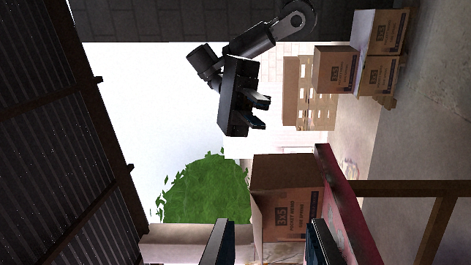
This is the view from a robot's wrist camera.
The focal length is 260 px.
Question: From the wrist camera view, how far is the spot at [305, 15] from the fingertips? Measure in cm. Roughly is fine. Say it as you would aloud.
Answer: Forty-one centimetres.

Question: Is the tool tip left of the spot at [245, 65]? (yes/no)
Answer: No.

Question: Determine if the end effector, advanced 60 centimetres along its pointing direction, would still be short of the spot at [245, 65]. (yes/no)
Answer: No.

Question: Need the vertical delta between the gripper's pointing axis and the spot at [245, 65] in tool coordinates. Measure in cm. Roughly is fine. Say it as you would aloud.
Answer: Up: eleven centimetres.

